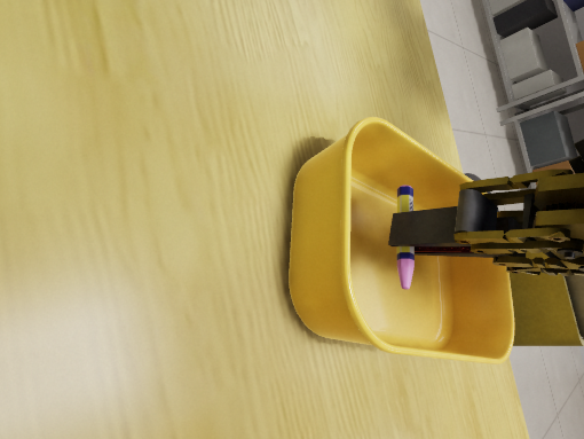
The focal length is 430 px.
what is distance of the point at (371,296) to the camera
35.6 centimetres

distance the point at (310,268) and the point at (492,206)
11.4 centimetres

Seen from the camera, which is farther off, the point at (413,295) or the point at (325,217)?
The point at (413,295)

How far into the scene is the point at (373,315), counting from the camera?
35.2 centimetres

